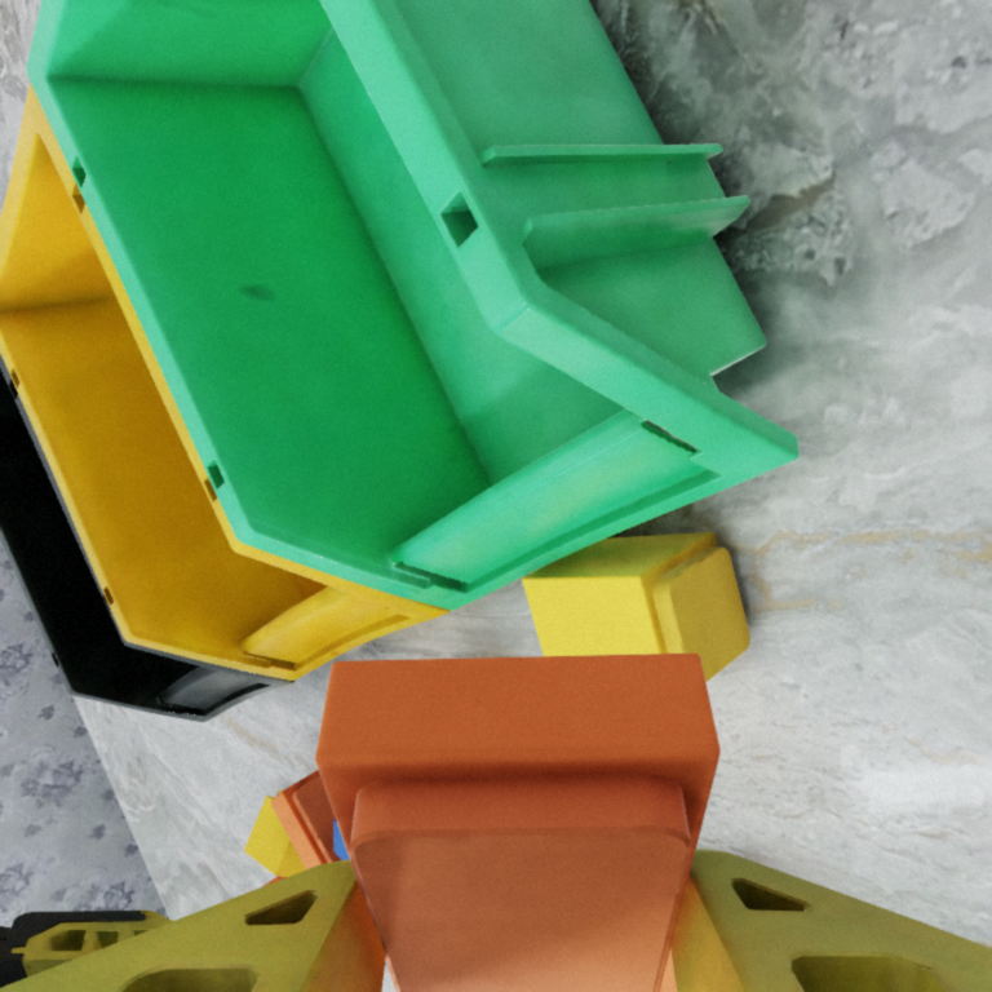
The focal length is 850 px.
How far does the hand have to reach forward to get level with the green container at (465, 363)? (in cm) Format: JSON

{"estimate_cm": 18}

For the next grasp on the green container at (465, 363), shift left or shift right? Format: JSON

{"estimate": "left"}

